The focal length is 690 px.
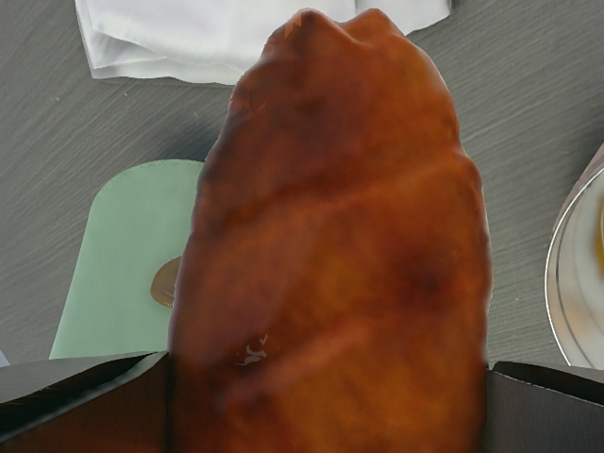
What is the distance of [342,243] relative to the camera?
0.08 metres

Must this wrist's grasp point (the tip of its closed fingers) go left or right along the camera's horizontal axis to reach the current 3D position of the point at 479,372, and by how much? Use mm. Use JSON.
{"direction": "right", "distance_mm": 17}

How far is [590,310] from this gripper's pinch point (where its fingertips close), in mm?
226

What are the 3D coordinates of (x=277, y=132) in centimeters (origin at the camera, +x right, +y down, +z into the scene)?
(-0.3, -1.1, 8.2)

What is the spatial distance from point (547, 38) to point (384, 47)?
0.22 metres

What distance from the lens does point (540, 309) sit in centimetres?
32.9

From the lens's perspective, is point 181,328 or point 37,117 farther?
point 37,117

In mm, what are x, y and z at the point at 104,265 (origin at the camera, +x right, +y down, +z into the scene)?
(-91, 18, 314)

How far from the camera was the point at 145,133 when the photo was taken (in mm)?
428

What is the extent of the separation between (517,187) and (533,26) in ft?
0.23

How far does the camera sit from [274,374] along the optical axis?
7.4 centimetres

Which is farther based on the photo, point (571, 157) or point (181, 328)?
point (571, 157)

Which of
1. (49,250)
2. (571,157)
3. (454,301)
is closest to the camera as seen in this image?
(454,301)

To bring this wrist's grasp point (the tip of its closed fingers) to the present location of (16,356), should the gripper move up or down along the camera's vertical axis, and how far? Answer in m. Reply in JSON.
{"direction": "down", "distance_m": 0.107}

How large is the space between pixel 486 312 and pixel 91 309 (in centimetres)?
24.3

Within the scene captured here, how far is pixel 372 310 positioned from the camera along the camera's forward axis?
3.01 inches

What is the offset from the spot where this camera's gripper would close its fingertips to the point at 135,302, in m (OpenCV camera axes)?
(-0.074, 0.016, 0.205)

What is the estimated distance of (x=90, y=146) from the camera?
0.46m

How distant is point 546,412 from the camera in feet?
0.20

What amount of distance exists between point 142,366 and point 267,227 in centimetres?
2.1

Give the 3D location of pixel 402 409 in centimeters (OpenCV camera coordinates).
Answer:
(1.1, 2.0, 7.5)

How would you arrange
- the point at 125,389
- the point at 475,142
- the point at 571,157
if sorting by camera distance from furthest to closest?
the point at 475,142, the point at 571,157, the point at 125,389

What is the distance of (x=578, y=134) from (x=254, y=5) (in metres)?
0.16

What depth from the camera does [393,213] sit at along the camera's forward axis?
79mm

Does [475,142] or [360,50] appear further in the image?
[475,142]

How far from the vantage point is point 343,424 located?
0.07 m
